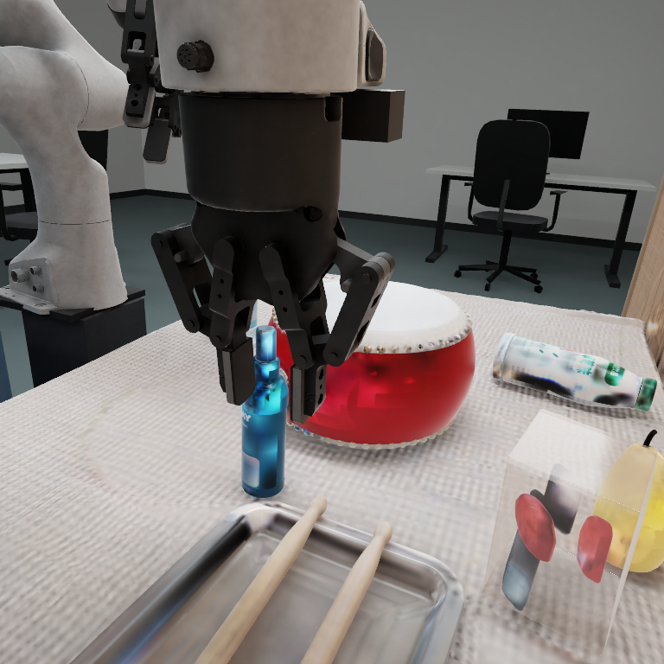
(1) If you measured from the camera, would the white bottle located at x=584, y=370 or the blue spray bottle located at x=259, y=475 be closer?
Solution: The blue spray bottle
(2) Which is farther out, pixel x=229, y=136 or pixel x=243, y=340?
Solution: Pixel x=243, y=340
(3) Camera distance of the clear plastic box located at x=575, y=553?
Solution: 13.4 inches
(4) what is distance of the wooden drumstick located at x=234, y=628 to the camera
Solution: 12.9 inches
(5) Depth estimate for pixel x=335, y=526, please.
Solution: 16.7 inches
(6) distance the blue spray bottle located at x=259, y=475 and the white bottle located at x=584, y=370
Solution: 16.4 inches
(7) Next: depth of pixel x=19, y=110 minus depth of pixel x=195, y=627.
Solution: 15.2 inches
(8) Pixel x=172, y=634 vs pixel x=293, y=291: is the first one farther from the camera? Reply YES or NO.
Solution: YES
